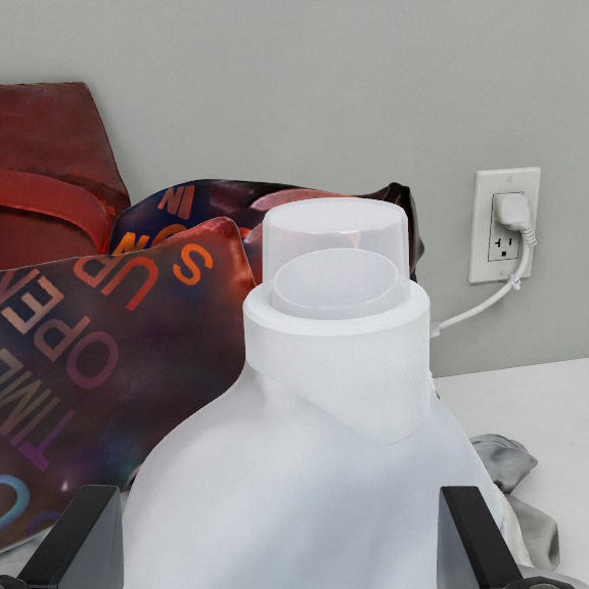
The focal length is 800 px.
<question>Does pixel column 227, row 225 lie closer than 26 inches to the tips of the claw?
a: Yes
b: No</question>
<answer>a</answer>
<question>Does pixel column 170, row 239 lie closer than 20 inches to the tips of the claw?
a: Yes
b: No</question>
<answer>a</answer>
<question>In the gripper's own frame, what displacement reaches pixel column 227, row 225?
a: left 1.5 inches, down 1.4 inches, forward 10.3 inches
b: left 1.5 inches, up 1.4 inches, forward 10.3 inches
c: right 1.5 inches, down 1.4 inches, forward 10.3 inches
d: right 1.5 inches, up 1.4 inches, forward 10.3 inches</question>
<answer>b</answer>
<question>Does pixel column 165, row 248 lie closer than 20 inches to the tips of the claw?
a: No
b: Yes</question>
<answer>b</answer>
